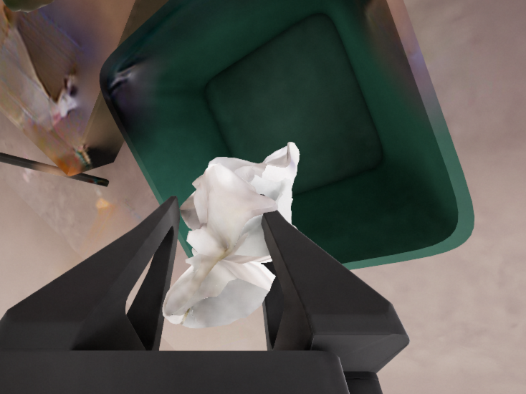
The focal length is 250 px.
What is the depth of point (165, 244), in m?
0.112
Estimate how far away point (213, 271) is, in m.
0.101
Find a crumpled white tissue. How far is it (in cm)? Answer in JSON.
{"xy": [212, 286], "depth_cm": 10.0}
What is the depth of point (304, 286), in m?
0.056
